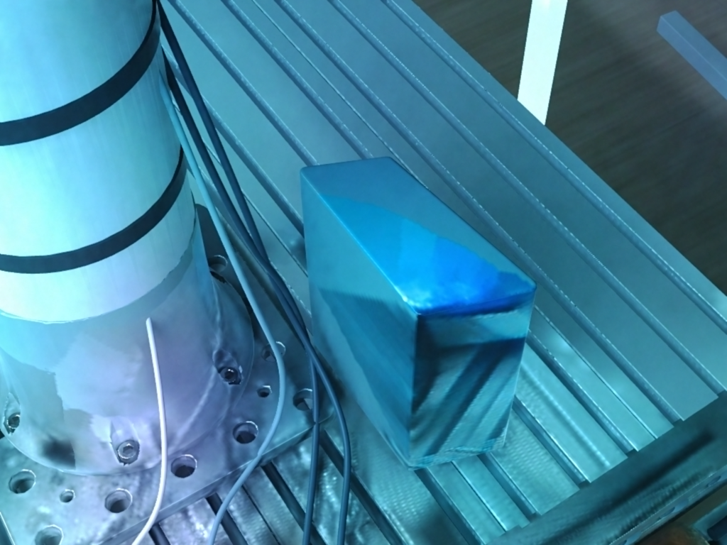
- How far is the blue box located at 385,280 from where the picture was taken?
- 54.2 centimeters
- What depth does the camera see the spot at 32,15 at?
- 41.0 centimeters
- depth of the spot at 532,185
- 81.2 centimeters
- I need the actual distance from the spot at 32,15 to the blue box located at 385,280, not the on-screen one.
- 22.0 centimeters
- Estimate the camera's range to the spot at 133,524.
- 63.5 centimeters
